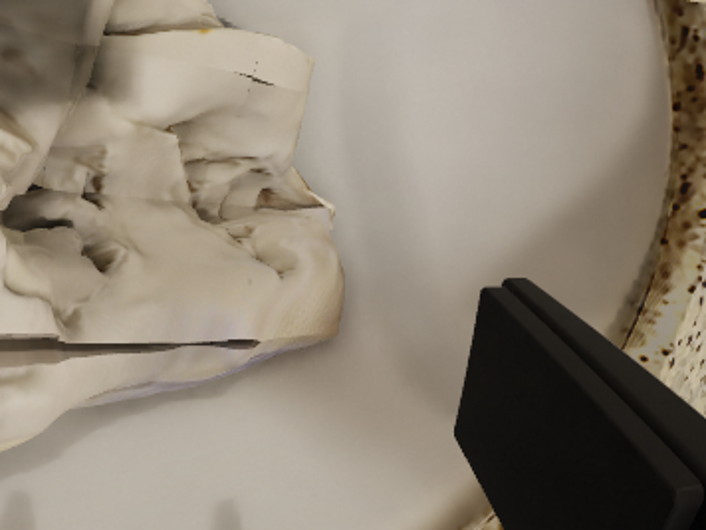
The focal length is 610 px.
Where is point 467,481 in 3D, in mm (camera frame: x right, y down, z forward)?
(49, 88, 237)

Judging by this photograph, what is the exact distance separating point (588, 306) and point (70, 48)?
0.23 meters

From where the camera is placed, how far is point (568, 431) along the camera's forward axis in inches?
2.10

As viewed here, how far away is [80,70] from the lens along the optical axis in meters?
0.19

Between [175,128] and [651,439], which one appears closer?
[651,439]

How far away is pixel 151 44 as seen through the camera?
20.3cm

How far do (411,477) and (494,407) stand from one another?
188 mm

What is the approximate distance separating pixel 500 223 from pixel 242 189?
12.0 centimetres

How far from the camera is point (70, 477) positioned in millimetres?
225

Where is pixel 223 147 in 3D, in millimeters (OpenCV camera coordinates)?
(-53, -48, 242)

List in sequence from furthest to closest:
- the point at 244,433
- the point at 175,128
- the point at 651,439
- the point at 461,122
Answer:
the point at 461,122
the point at 244,433
the point at 175,128
the point at 651,439

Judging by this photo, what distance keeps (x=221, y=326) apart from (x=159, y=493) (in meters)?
0.08

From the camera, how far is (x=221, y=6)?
0.26 m

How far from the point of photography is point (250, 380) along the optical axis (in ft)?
0.89

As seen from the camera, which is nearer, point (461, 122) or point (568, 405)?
point (568, 405)

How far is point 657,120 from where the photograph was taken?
0.24 m

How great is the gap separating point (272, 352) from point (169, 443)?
0.06 m

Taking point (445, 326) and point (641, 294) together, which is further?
point (445, 326)

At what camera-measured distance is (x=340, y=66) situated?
27.9 cm

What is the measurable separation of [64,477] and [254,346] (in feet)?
0.33

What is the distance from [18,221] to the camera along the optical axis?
0.21 m

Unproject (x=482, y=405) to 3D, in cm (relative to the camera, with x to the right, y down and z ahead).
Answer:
(1.6, 1.7, 7.3)

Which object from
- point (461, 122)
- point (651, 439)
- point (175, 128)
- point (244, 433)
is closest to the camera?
point (651, 439)
